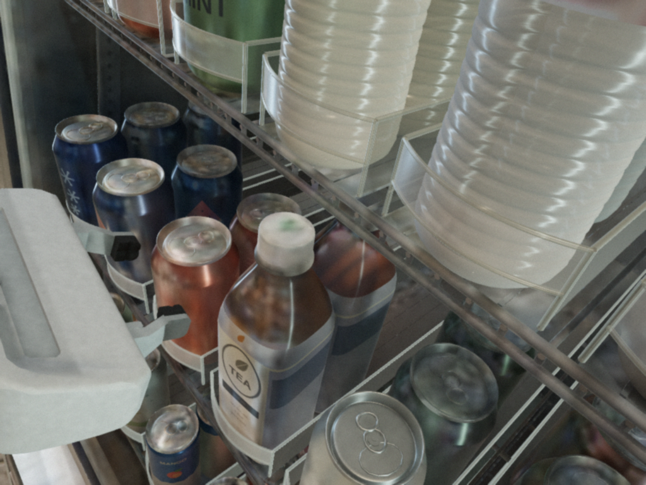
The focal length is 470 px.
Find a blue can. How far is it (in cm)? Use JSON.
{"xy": [164, 455], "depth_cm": 45.3}
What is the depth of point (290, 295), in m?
0.251
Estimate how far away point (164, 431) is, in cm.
46.8
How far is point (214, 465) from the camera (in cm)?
53.4
